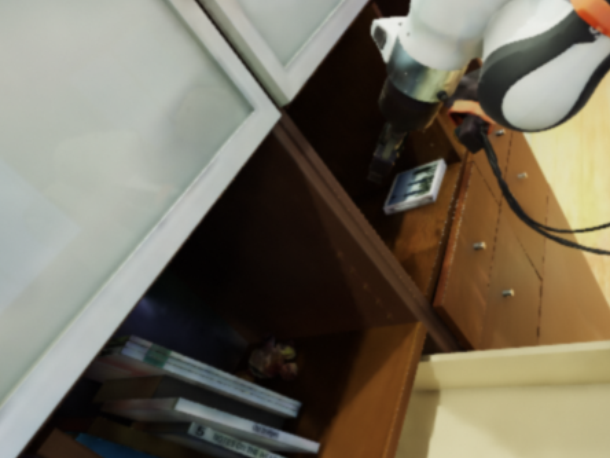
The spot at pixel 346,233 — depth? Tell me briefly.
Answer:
About 60.6 cm from the camera.
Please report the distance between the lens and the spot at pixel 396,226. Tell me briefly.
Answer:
About 88.9 cm from the camera.
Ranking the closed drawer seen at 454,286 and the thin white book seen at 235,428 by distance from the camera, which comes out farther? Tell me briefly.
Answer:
The closed drawer, by depth.
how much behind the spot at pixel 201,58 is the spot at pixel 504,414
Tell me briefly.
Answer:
Approximately 15.6 cm.
